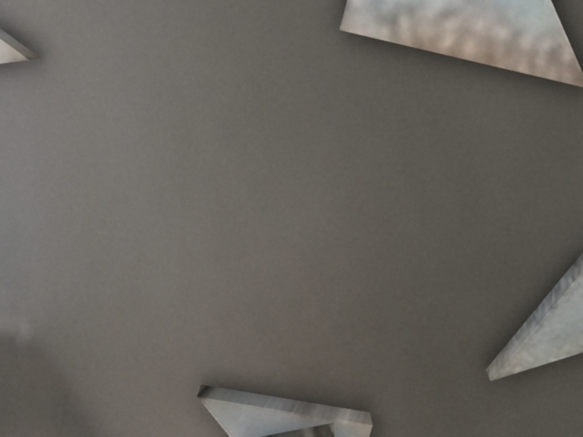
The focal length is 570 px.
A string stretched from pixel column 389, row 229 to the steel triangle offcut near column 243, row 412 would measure 0.038 meters.
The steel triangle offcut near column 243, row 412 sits 0.092 meters from the camera.
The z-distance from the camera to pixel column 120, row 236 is 0.085 meters.
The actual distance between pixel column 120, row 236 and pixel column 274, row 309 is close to 0.026 meters.
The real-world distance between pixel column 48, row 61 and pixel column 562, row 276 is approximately 0.079 meters.
